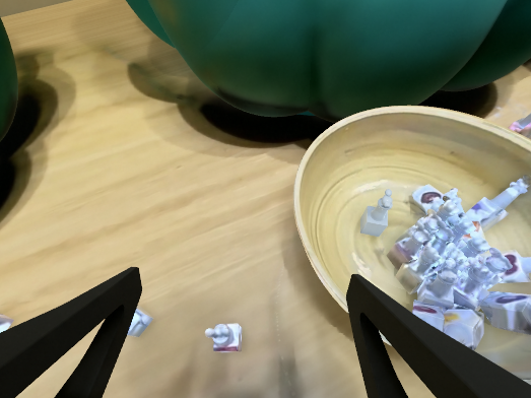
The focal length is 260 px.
Do I correct left or right to get aligned with the pale blue knobbed block seen at (514, 318)? Reply in plain English.
Right, no doubt.
If the end effector travels 14 cm straight along where it's pointed, does it stop short of the pale blue knobbed block seen at (514, 318)?
nope
Estimate the left/right move needed to align the gripper with pixel (319, 55). Use centimetres. Reply in plain English.
Looks like 6.9 cm to the right.
Tell me the sideways offset of pixel (484, 323) relative to the end effector. Use centimetres. Reply in plain English.
Something like 22.5 cm to the right.
How far ahead of the fingertips, along the gripper's axis, is pixel (357, 263), in centimetres? Reply in plain English.
It's 16.6 cm.
what sideways move puts the gripper in line with pixel (357, 263), in centimetres? Reply in plain English.
Around 12.4 cm to the right.
Give me the depth of pixel (484, 323). Use centimetres. Reply in plain English.
The camera is 25.3 cm from pixel (484, 323).
